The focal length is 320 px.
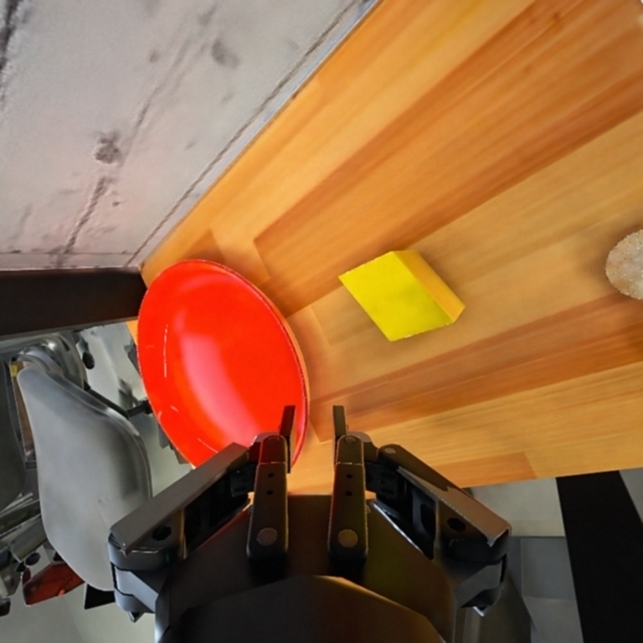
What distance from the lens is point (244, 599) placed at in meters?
0.062

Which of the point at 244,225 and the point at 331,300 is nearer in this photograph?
the point at 331,300

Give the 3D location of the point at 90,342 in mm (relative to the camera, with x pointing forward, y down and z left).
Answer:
(1667, 108, 1218)

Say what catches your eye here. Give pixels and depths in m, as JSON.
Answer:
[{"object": "yellow block", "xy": [420, 303], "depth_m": 0.132}]

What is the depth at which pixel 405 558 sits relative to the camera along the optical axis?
96mm

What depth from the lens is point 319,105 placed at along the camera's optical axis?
0.585 feet

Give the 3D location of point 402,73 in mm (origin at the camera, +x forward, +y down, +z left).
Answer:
(154, -121, -39)

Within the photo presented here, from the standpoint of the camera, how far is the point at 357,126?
17.0 centimetres

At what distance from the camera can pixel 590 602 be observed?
31.3cm

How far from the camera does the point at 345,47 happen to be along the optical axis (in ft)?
0.542

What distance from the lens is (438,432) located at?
18.2 centimetres

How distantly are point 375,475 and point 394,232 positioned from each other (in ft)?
0.402

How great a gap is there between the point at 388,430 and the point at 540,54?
195 millimetres

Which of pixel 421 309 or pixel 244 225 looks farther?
pixel 244 225

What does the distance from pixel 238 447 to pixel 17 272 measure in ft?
0.700

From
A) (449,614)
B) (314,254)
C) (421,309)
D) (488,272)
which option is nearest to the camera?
(449,614)

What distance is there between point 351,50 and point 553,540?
3.081ft

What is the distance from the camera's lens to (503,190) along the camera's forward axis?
143mm
